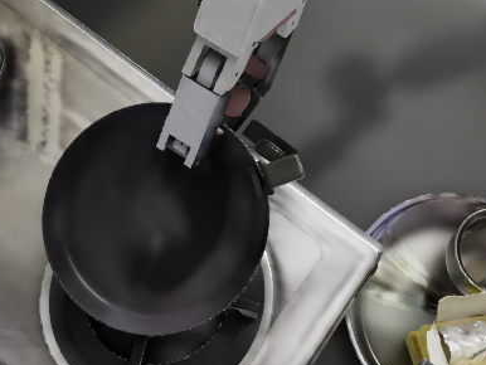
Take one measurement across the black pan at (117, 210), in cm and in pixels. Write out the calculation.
Actual size ≈ 20.0 cm
Edge pixels: (55, 167), (257, 268)
Size in the image = √((257 - 55)² + (268 - 167)²) = 226 px
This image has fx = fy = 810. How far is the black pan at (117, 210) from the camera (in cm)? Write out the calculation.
Depth = focal length · actual size / size in the image = 810 · 20.0 / 226 = 71.7 cm
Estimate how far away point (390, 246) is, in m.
0.92
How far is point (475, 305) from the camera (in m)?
0.75
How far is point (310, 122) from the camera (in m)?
0.99
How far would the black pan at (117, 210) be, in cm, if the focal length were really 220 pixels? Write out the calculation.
Depth = focal length · actual size / size in the image = 220 · 20.0 / 226 = 19.5 cm
